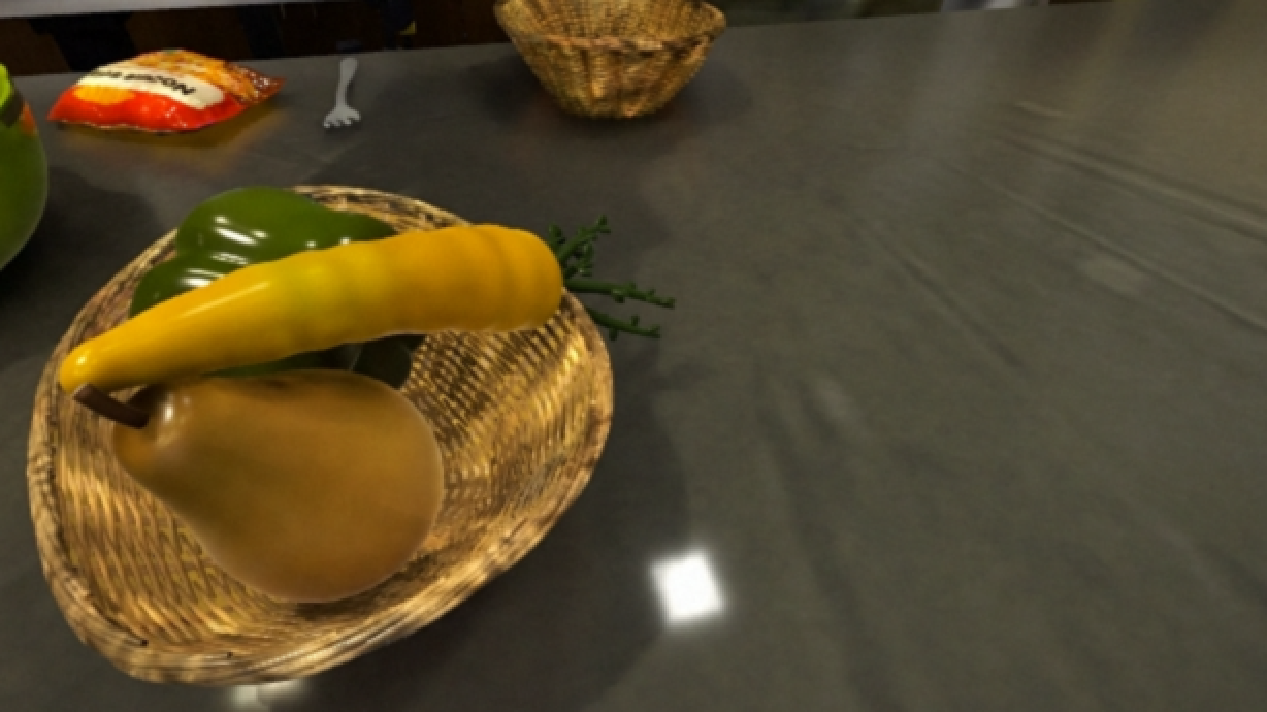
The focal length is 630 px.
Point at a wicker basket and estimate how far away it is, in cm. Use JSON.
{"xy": [622, 31], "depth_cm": 59.3}
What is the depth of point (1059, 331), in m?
0.304
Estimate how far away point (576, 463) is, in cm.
16.6
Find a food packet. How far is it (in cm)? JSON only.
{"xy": [186, 77], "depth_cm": 47.9}
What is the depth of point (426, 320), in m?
0.179
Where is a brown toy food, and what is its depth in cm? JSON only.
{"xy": [366, 498], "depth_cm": 15.9}
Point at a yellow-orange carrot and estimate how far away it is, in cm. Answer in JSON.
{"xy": [533, 281], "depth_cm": 20.0}
